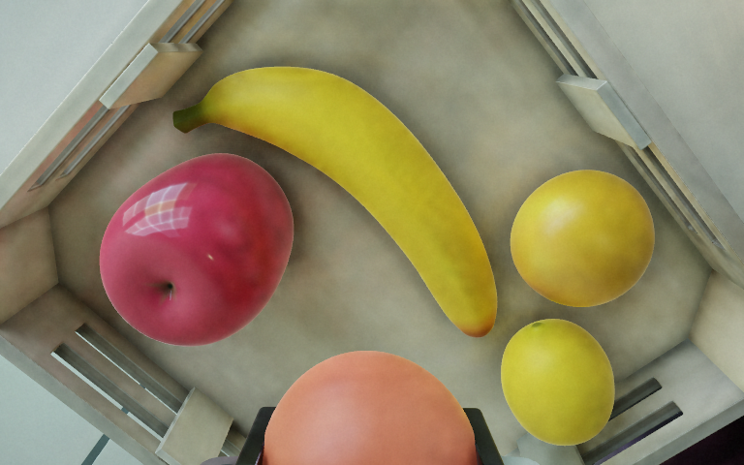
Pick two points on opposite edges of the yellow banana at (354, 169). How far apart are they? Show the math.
Real span ≈ 14.3 cm
Opposite edges: (225, 77), (491, 266)
Span in pixels = √((491 - 225)² + (266 - 77)²) = 326 px
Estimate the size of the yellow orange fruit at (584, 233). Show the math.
Real span ≈ 6.0 cm
Opposite edges: (551, 301), (614, 175)
Span in pixels = √((614 - 551)² + (301 - 175)²) = 141 px
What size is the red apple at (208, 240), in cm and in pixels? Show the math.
Real span ≈ 8.6 cm
Opposite edges: (127, 322), (272, 177)
Span in pixels = √((272 - 127)² + (322 - 177)²) = 205 px
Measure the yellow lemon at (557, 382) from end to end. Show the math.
Real span ≈ 5.3 cm
Opposite edges: (509, 406), (608, 357)
Span in pixels = √((608 - 509)² + (406 - 357)²) = 110 px
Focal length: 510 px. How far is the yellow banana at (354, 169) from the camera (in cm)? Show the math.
Distance from the camera = focal length · real span / span in pixels = 510 · 14.3 / 326 = 22.4 cm
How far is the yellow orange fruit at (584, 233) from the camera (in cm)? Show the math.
Distance from the camera = focal length · real span / span in pixels = 510 · 6.0 / 141 = 21.7 cm
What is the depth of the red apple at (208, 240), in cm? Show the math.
Distance from the camera = focal length · real span / span in pixels = 510 · 8.6 / 205 = 21.4 cm
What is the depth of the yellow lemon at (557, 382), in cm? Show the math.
Distance from the camera = focal length · real span / span in pixels = 510 · 5.3 / 110 = 24.6 cm
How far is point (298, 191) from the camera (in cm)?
25.6
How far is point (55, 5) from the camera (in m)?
0.23
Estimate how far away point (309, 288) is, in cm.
27.4
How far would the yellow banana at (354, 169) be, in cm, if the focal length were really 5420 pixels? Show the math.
Distance from the camera = focal length · real span / span in pixels = 5420 · 14.3 / 326 = 237.7 cm
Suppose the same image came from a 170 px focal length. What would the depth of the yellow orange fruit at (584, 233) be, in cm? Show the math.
Distance from the camera = focal length · real span / span in pixels = 170 · 6.0 / 141 = 7.2 cm
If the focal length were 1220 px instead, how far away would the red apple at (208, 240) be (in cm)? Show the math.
Distance from the camera = focal length · real span / span in pixels = 1220 · 8.6 / 205 = 51.2 cm
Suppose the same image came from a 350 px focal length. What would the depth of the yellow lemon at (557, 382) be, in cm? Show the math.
Distance from the camera = focal length · real span / span in pixels = 350 · 5.3 / 110 = 16.9 cm
